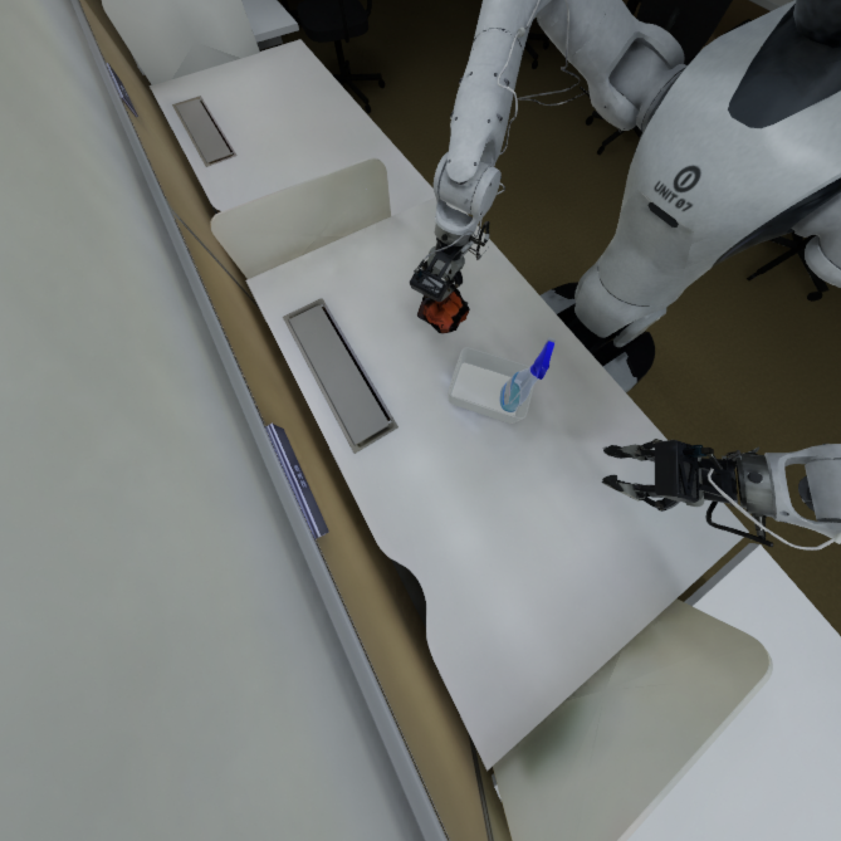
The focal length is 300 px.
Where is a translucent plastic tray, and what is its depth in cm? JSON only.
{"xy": [478, 390], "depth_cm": 86.5}
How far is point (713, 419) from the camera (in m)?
1.62
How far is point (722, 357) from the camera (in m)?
1.75
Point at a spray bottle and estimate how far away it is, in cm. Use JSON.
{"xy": [521, 386], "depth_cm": 71.7}
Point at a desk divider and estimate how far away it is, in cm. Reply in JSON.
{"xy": [665, 732], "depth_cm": 49.4}
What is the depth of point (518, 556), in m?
0.72
